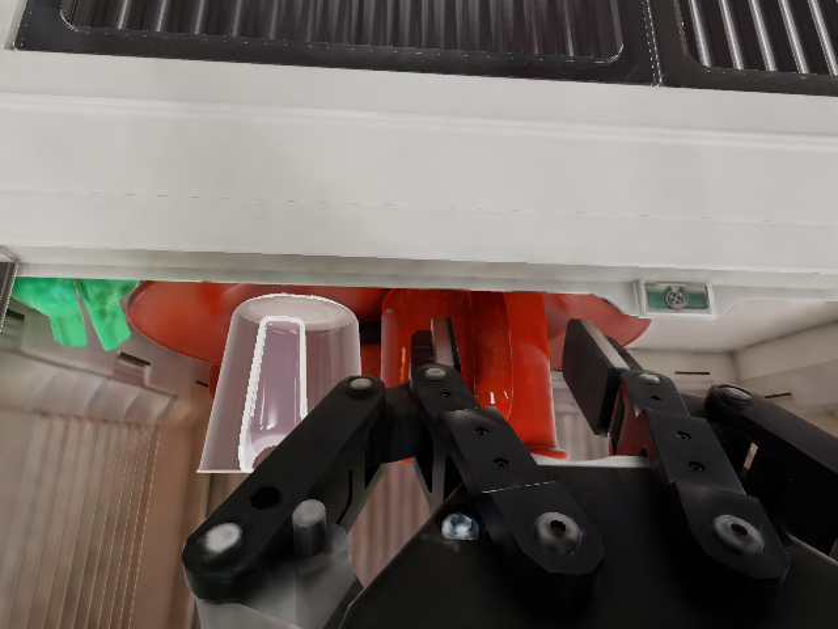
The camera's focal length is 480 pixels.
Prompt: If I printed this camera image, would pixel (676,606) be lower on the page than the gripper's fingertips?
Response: Yes.

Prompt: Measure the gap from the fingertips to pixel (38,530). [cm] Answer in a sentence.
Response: The separation between the fingertips and pixel (38,530) measures 21 cm.

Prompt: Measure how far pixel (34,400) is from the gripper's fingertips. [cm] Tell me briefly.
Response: Distance from the fingertips to pixel (34,400): 19 cm.

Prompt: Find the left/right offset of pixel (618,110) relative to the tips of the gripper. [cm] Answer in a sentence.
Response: I need to move sideways to line up with pixel (618,110), and the move is 3 cm right.

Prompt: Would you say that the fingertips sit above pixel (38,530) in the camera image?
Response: Yes.

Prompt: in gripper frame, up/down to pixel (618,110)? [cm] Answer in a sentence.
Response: Aligning the fingers with pixel (618,110), as seen in the wrist camera, takes a vertical move of 7 cm up.

